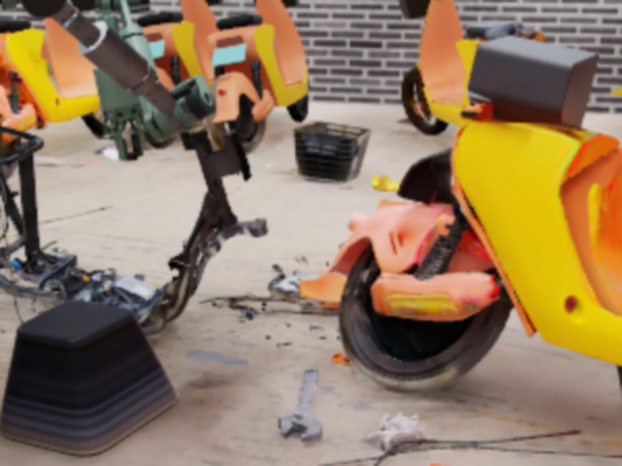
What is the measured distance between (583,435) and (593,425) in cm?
6.0

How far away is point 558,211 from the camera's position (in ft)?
6.44

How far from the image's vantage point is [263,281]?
3.03m

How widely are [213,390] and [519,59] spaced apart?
0.98m

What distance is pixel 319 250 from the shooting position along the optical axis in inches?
132.53

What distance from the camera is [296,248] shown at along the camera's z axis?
3.39m

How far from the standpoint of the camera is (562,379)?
7.737ft

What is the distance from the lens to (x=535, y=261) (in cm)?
199.1

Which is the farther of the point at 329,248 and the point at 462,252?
the point at 329,248

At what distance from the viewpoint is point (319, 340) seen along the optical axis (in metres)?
2.57

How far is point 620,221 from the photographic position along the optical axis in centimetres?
191.7

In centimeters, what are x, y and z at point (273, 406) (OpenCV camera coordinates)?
(-8.2, 37.7, 217.9)

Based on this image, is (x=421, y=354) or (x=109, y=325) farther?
(x=421, y=354)

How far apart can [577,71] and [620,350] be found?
56.1 centimetres

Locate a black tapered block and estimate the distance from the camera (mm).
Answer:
(73,363), 1933 mm

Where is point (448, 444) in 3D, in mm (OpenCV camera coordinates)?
(275, 423, 2030)

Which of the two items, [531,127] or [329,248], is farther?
[329,248]

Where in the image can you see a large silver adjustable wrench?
(298, 419)

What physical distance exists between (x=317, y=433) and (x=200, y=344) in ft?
1.95
